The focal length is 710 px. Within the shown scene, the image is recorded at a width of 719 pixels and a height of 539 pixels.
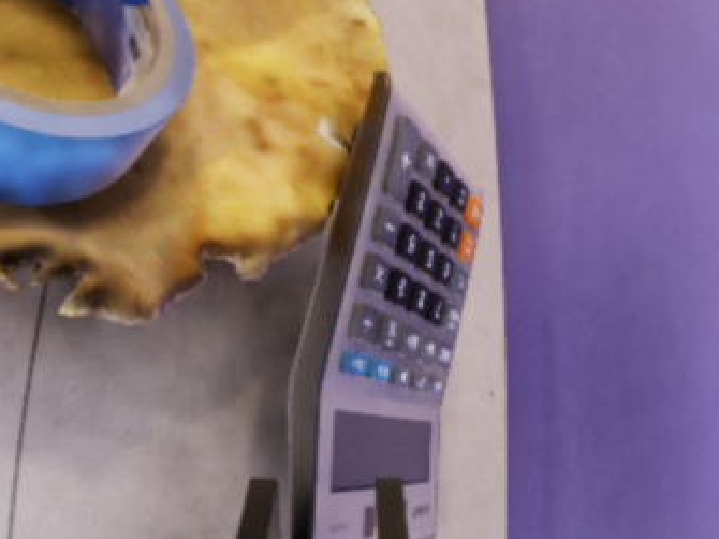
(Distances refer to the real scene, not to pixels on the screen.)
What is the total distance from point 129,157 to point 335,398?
84 millimetres

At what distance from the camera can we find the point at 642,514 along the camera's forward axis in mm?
295

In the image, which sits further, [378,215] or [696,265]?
[696,265]

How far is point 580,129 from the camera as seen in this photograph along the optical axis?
37.7 centimetres

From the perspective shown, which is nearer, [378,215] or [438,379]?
[378,215]

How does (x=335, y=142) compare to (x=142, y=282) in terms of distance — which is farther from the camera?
(x=335, y=142)

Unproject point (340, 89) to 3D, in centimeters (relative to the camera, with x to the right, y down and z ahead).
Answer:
(-0.6, -5.7, 22.0)

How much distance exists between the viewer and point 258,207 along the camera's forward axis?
180 millimetres

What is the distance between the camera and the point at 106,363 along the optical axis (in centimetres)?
18.9

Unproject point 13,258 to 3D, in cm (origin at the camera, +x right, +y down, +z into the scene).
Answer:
(-7.0, -0.2, 13.1)

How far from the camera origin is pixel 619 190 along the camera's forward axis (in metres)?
0.35

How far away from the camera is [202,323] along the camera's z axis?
21.6cm

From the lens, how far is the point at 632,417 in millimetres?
313

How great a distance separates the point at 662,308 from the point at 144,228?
0.824ft

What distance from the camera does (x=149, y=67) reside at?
169mm

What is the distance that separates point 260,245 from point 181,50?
0.06 m

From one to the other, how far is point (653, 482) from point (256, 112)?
23.9 cm
